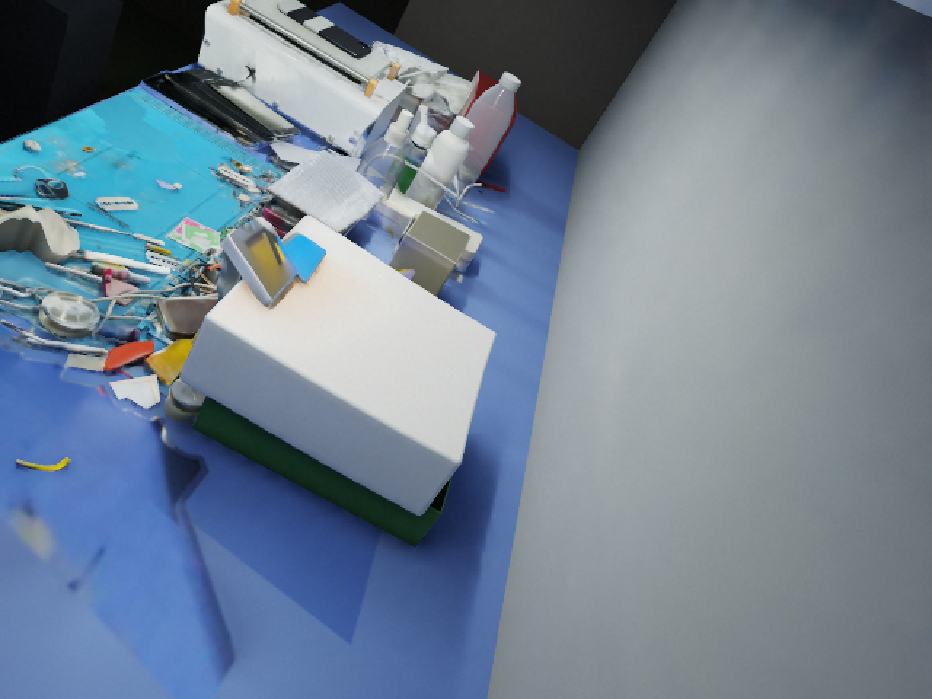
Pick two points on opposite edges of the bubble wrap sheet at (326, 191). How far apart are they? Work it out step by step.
Physical size ≈ 9.8 cm
Edge pixels: (293, 169), (364, 216)
Size in the image = sqrt((364 - 293)^2 + (216 - 169)^2) = 85 px
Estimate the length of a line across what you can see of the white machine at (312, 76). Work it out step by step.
Physical size ≈ 29.1 cm
Edge pixels: (205, 17), (389, 119)
Size in the image = sqrt((389 - 205)^2 + (119 - 17)^2) = 210 px
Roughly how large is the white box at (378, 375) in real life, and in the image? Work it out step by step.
Physical size ≈ 22.0 cm
Edge pixels: (230, 289), (468, 428)
Size in the image = sqrt((468 - 230)^2 + (428 - 289)^2) = 276 px
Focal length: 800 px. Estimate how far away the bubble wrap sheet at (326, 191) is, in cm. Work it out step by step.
Distance from the camera = focal length * physical size / size in the image = 800 * 9.8 / 85 = 92.2 cm
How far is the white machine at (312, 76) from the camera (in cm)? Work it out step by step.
Distance from the camera = focal length * physical size / size in the image = 800 * 29.1 / 210 = 110.9 cm
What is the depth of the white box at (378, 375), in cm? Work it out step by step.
Distance from the camera = focal length * physical size / size in the image = 800 * 22.0 / 276 = 63.8 cm
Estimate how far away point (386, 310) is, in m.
0.72
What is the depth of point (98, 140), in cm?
90.1
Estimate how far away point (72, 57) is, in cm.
116.7
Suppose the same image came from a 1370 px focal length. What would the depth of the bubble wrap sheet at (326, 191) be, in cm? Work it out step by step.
Distance from the camera = focal length * physical size / size in the image = 1370 * 9.8 / 85 = 158.0 cm
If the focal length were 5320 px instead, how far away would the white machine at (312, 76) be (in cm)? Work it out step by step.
Distance from the camera = focal length * physical size / size in the image = 5320 * 29.1 / 210 = 737.2 cm
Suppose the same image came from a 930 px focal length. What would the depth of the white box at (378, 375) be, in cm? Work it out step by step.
Distance from the camera = focal length * physical size / size in the image = 930 * 22.0 / 276 = 74.1 cm
